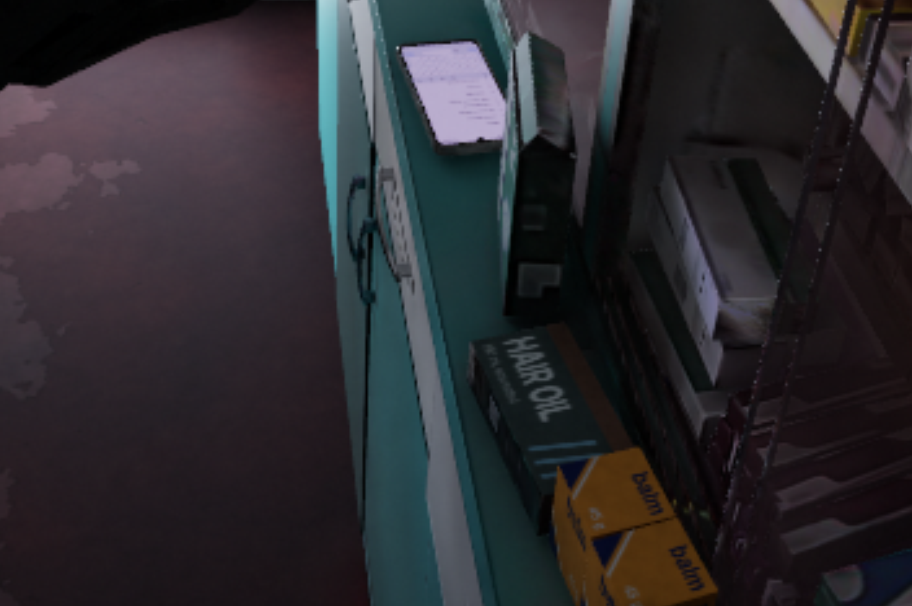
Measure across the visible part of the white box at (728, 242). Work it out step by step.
Real size ≈ 4.7 cm
Opposite edges: (683, 258), (756, 233)
Apparent size = sqrt((756 - 683)^2 + (258 - 233)^2) = 77 px
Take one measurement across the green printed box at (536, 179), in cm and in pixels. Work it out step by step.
Real size ≈ 19.4 cm
Opposite edges: (524, 315), (549, 41)
Apparent size = sqrt((549 - 524)^2 + (315 - 41)^2) = 275 px
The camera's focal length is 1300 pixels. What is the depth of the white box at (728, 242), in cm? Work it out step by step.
Distance from the camera = focal length * real size / apparent size = 1300 * 4.7 / 77 = 79.4 cm
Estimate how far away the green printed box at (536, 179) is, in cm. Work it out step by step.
Distance from the camera = focal length * real size / apparent size = 1300 * 19.4 / 275 = 91.7 cm
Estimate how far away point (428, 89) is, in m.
1.11
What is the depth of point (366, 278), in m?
1.53
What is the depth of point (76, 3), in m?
0.33
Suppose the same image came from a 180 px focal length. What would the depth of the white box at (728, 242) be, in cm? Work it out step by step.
Distance from the camera = focal length * real size / apparent size = 180 * 4.7 / 77 = 11.0 cm
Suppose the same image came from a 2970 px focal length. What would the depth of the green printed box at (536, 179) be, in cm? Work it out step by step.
Distance from the camera = focal length * real size / apparent size = 2970 * 19.4 / 275 = 209.5 cm
